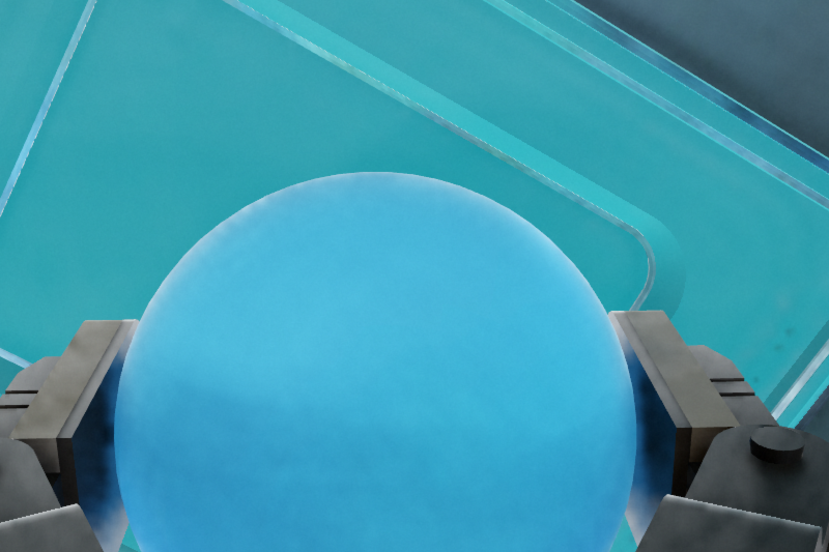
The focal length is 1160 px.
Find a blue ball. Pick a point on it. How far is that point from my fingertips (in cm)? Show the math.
Where the fingertips would meet: pixel (374, 386), depth ≈ 15.6 cm
Blue ball: pixel (298, 401), depth ≈ 11.4 cm
Forward = object depth - fingertip depth = 11.4 - 15.6 = -4.2 cm
Right of the fingertips ≈ -0.8 cm
Down from the fingertips ≈ -0.2 cm
Straight-line distance = √(forward² + right² + down²) = √((-4.2)² + (-0.8)² + (-0.2)²) = 4.3 cm
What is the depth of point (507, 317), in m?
0.12
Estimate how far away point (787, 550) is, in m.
0.09
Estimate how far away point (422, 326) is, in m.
0.12
